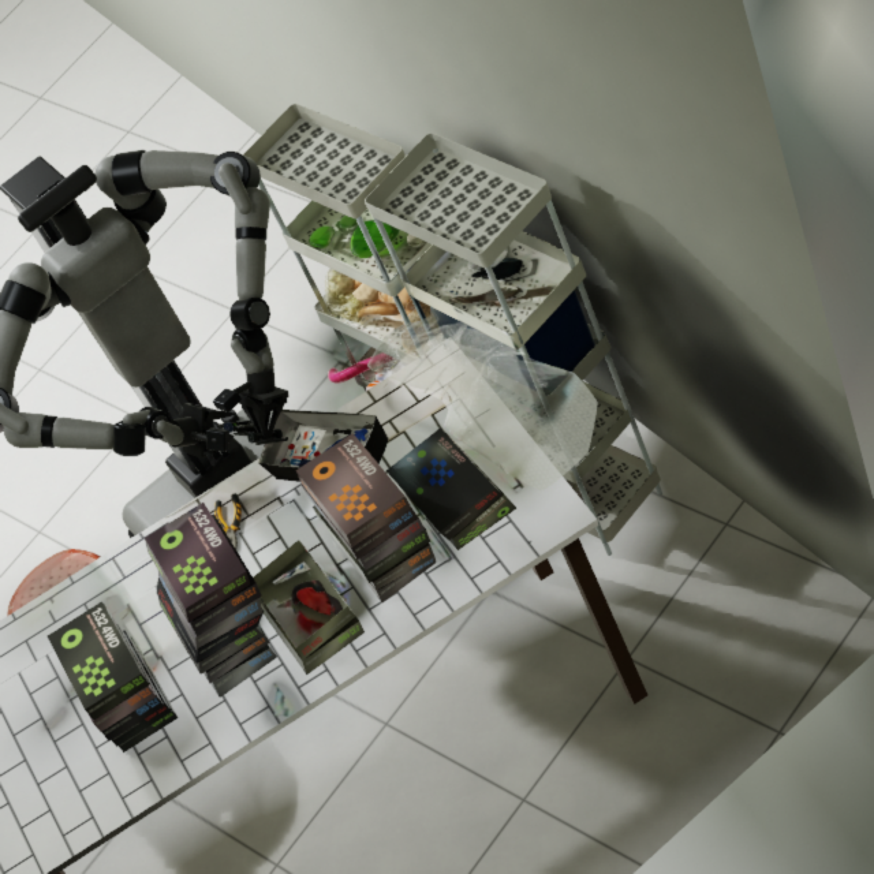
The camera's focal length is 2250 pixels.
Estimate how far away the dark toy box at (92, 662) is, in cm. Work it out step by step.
Actual span: about 12.7 cm
Opposite edges: (68, 676), (126, 644)
Span in the image = sqrt((126 - 68)^2 + (676 - 644)^2) = 66 px
Distance = focal length * actual span / span in the image = 2250 * 12.7 / 66 = 433.0 cm
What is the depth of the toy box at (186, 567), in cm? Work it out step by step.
Actual span: about 14.6 cm
Opposite edges: (164, 581), (228, 542)
Span in the image = sqrt((228 - 164)^2 + (581 - 542)^2) = 75 px
Distance = focal length * actual span / span in the image = 2250 * 14.6 / 75 = 438.0 cm
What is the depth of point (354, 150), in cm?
472.6
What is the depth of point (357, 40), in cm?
513.6
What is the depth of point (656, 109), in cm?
403.0
